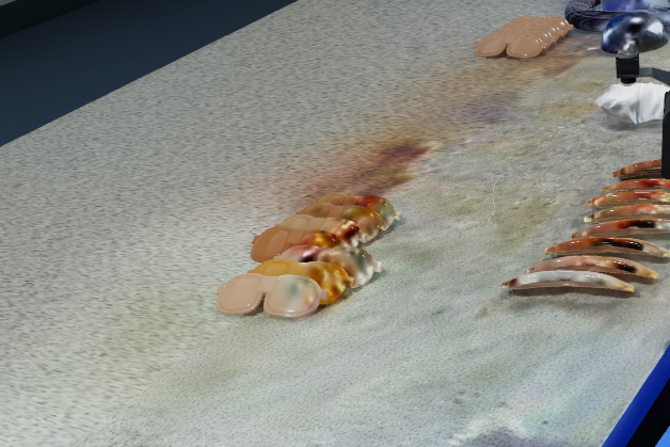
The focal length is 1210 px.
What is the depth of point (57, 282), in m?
1.389
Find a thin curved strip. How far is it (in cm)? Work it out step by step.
Location: (620, 262)
Opposite edges: (537, 263), (649, 267)
Apparent size = √((649 - 537)² + (267 - 263)²) = 112 px
True size ≈ 10.8 cm
Distance = focal length · true size / apparent size = 1210 · 10.8 / 112 = 116.7 cm
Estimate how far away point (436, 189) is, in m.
1.471
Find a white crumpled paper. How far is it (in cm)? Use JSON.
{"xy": [651, 96], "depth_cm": 155.7}
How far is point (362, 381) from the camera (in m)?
1.085
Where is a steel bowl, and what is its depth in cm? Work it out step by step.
Location: (624, 31)
Opposite edges: (602, 33), (664, 30)
Apparent size = √((664 - 602)² + (33 - 30)²) = 62 px
True size ≈ 9.3 cm
Distance = focal length · true size / apparent size = 1210 · 9.3 / 62 = 181.5 cm
